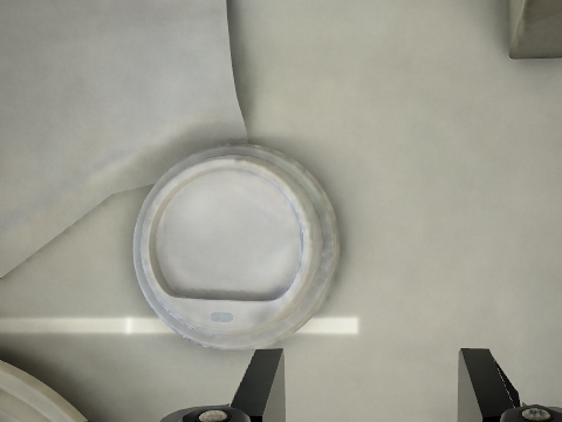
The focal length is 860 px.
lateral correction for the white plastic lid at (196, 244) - left
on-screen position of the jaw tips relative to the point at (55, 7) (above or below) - below
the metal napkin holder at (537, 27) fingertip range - 20.1 cm
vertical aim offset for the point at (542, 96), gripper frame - up 5.7 cm
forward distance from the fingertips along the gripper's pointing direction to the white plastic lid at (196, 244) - 18.4 cm
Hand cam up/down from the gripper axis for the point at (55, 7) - up
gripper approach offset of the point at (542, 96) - 20.5 cm
